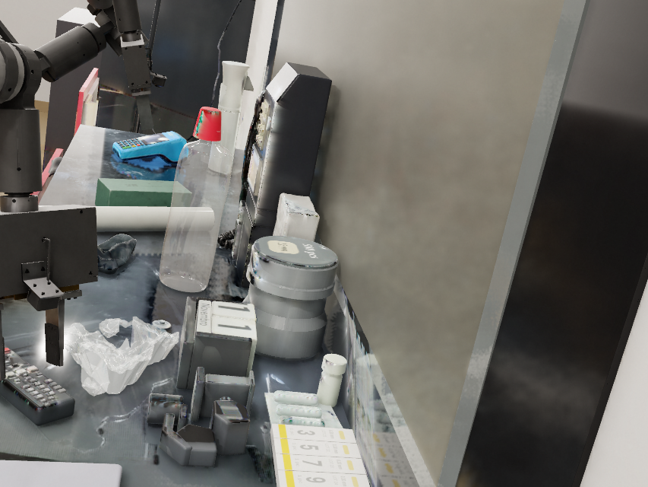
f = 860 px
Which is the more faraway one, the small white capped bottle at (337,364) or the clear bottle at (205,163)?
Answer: clear bottle
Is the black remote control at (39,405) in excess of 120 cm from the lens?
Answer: No
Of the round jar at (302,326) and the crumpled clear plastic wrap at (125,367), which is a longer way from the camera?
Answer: round jar
